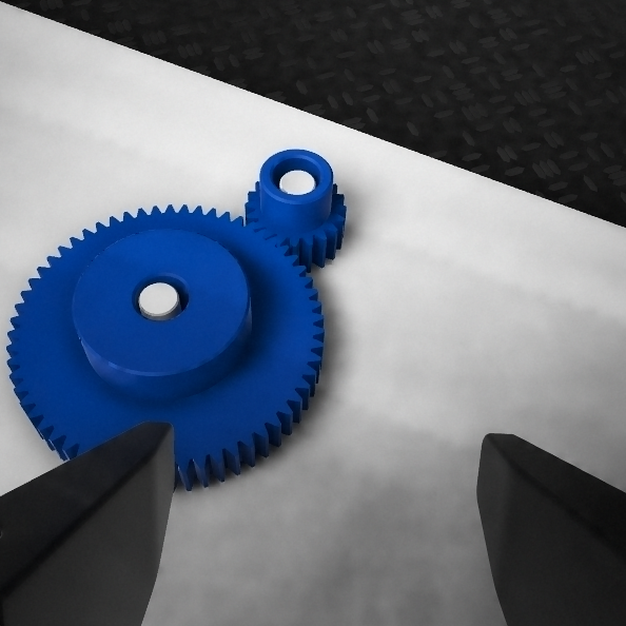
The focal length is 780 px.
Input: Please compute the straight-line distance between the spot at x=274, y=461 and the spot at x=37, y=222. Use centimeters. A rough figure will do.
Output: They're about 8 cm apart.
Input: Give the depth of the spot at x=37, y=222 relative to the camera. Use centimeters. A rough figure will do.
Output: Close to 18 cm.
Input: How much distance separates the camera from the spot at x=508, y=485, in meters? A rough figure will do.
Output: Its depth is about 0.10 m.
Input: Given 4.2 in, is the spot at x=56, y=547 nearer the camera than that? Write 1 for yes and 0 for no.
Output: 1
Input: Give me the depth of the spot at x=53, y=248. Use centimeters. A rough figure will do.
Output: It's about 18 cm away.
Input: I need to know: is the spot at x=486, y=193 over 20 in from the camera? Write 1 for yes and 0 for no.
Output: 0
